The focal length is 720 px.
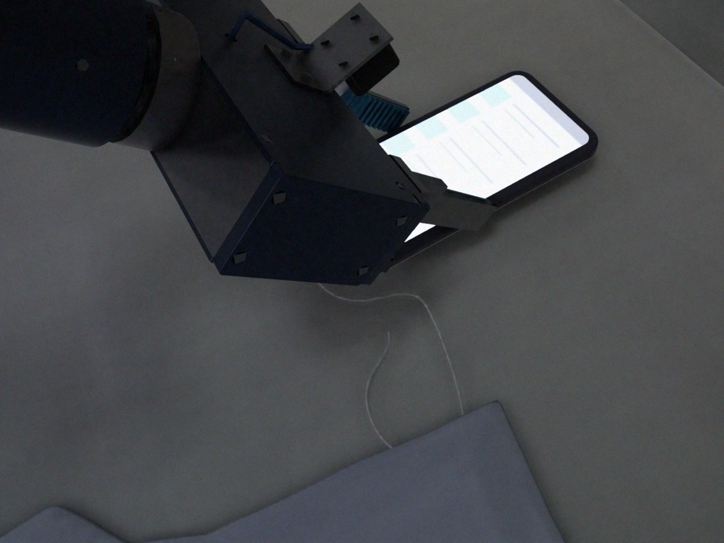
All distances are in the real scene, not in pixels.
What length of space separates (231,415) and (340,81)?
0.169m

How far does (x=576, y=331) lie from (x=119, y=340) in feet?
0.778

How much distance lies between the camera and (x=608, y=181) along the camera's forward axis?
0.404 meters

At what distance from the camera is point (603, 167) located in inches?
16.15

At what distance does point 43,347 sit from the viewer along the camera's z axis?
0.387 meters

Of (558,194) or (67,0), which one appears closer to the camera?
(67,0)

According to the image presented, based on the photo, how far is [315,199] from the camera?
0.759 feet

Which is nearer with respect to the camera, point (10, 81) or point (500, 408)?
point (10, 81)

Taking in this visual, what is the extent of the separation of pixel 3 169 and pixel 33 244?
0.232 feet

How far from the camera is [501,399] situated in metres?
0.342

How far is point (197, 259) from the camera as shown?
0.407m

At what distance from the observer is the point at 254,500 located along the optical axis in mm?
330

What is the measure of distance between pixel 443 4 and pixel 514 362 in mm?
276

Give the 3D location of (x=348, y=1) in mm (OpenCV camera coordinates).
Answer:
(-10, -193, 517)

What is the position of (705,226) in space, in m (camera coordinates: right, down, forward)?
(0.181, -0.024, 0.381)

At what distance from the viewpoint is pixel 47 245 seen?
0.426m

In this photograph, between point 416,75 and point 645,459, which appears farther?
point 416,75
